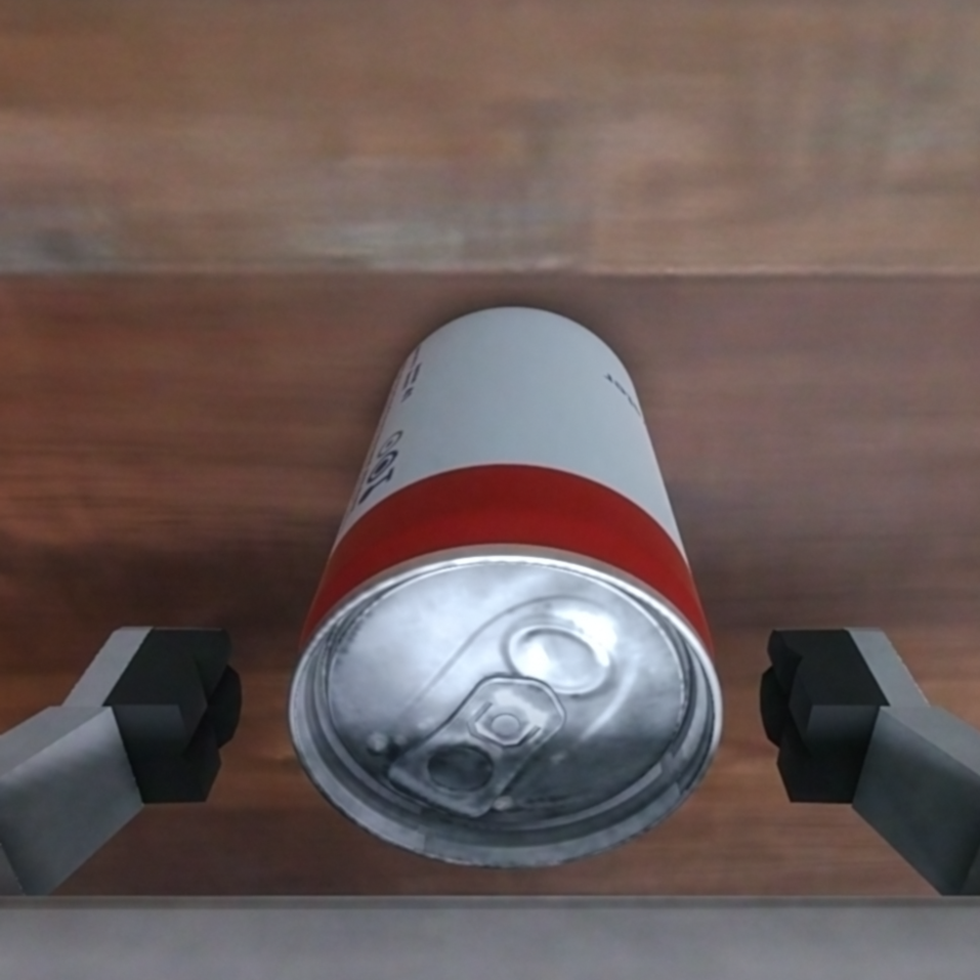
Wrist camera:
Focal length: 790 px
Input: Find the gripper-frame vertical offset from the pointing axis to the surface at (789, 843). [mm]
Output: down by 134 mm
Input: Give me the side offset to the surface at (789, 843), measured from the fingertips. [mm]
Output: right by 84 mm
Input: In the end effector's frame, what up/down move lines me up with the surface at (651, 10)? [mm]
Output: up by 86 mm
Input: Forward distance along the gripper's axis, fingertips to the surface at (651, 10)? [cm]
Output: approximately 7 cm
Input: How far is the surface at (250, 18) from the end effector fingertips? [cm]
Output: approximately 12 cm
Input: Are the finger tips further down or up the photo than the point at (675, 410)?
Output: down
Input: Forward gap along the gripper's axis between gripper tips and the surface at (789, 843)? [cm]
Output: approximately 7 cm
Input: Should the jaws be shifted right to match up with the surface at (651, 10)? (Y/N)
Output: Y
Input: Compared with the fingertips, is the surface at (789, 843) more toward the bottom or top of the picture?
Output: bottom
